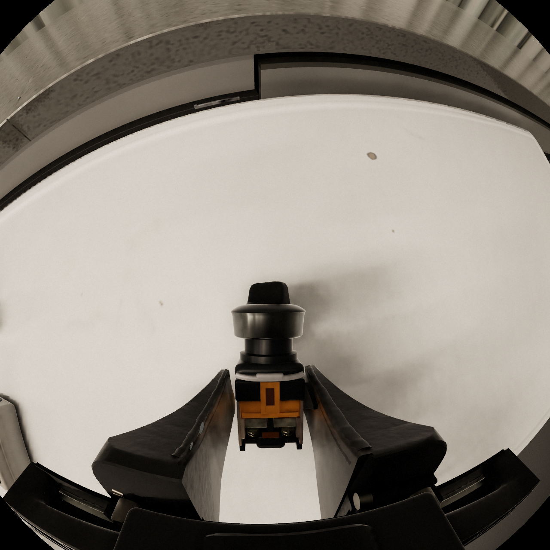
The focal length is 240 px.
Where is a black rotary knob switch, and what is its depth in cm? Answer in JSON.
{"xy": [278, 392], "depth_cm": 8.8}
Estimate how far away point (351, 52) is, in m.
0.13
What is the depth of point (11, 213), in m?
0.16
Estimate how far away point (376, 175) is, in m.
0.18
